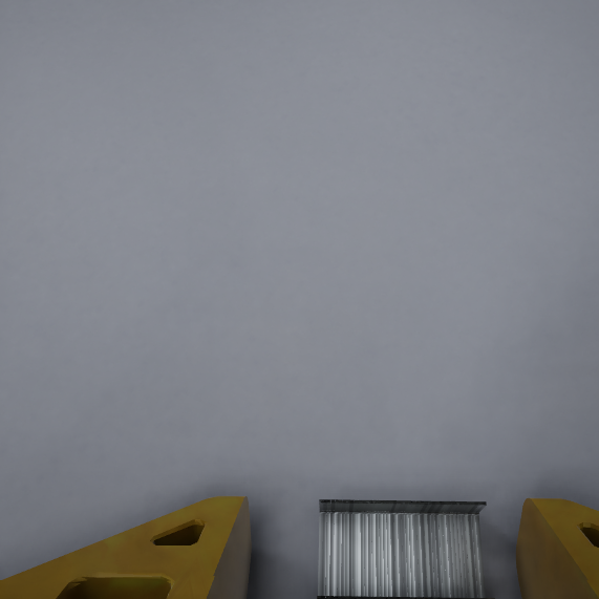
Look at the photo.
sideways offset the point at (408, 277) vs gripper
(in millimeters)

From here, 6 mm to the right.

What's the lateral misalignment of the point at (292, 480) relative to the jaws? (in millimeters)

Something like 13 mm to the left.

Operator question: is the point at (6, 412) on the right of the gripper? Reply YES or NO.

NO.

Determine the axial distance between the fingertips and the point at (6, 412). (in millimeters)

Looks like 18 mm.

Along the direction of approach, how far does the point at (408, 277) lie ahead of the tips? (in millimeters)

Approximately 39 mm.

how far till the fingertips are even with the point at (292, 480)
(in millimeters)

9 mm from the fingertips.

